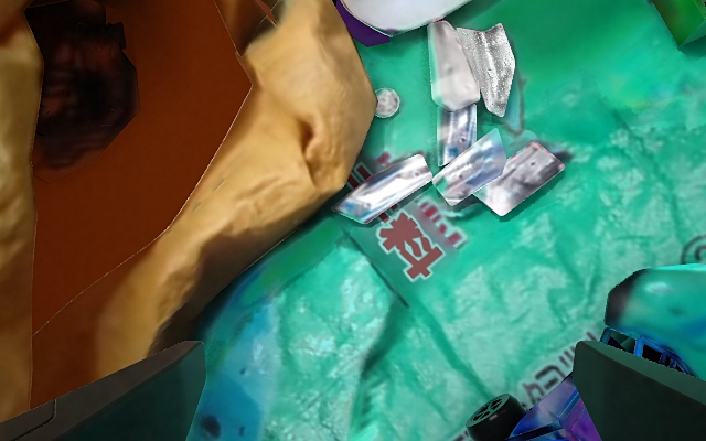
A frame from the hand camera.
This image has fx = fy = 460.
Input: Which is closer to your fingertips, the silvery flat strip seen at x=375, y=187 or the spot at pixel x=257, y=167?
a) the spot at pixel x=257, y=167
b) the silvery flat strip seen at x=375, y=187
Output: a
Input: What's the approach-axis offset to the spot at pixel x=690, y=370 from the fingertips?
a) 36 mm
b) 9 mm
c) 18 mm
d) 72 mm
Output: d
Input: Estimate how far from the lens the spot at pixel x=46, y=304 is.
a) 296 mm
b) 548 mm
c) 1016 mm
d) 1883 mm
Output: a
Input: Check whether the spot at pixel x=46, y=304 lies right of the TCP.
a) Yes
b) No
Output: b
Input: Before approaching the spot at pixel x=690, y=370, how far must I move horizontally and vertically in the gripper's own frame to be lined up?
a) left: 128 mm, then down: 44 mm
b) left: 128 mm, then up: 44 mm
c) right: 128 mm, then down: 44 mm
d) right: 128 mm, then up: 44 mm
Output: c
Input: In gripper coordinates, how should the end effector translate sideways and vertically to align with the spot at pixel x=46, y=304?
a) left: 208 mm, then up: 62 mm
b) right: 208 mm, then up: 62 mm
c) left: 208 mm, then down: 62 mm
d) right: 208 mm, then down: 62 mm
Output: c
